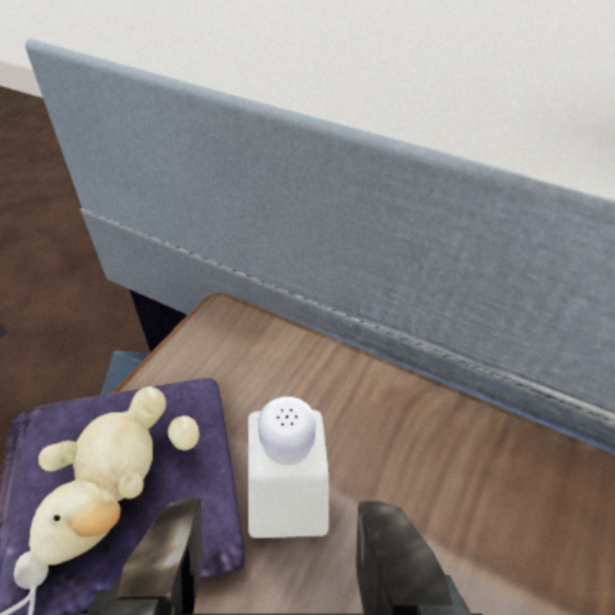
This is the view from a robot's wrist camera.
distance camera the yellow duck located at column 84, row 511
=> 7.0 inches
Camera distance of the white container located at column 271, row 445?
=> 6.6 inches
Depth to the point at column 511, row 587, please.
=> 8.2 inches
The point at column 277, row 567 vs the point at column 311, row 207: is the first one nearer the camera? Reply YES or NO.
=> YES
